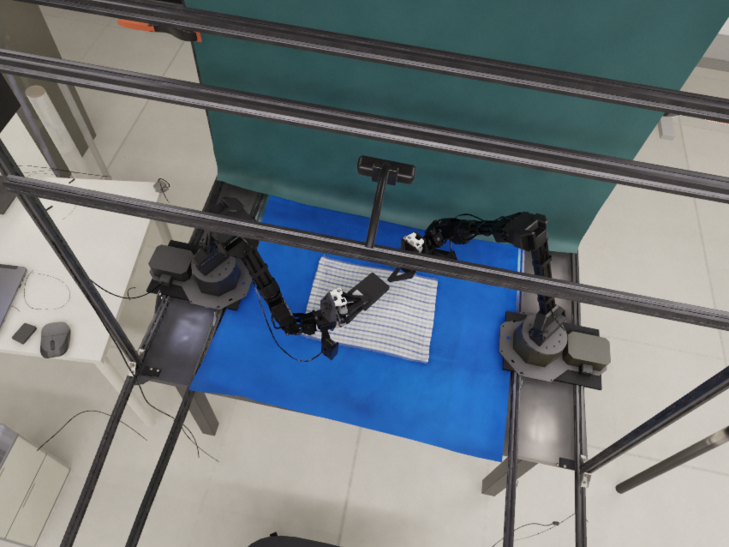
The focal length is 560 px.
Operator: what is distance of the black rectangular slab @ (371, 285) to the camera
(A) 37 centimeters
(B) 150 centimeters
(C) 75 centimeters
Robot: (B)
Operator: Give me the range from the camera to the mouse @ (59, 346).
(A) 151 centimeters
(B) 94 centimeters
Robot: (A)
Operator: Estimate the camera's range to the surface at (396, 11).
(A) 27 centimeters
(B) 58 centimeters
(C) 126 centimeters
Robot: (C)
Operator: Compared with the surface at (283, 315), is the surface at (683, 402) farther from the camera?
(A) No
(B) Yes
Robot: (A)
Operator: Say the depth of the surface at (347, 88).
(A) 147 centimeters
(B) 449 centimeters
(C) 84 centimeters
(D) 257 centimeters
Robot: (A)
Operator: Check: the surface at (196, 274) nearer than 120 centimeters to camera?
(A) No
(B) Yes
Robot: (A)
